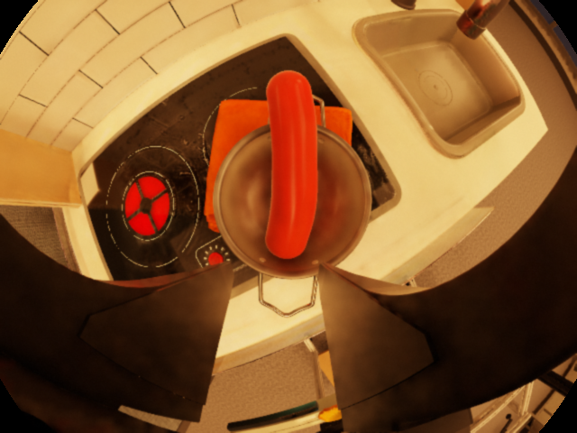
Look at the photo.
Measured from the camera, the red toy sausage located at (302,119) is 11.1 centimetres away.
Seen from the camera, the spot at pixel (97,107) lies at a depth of 16.1 centimetres.
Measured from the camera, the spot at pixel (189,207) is 17.2 centimetres away.
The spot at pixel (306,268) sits 13.8 centimetres from the camera.
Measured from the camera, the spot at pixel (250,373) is 80.9 centimetres away.
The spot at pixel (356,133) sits 16.9 centimetres from the camera.
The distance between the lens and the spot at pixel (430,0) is 17.3 centimetres.
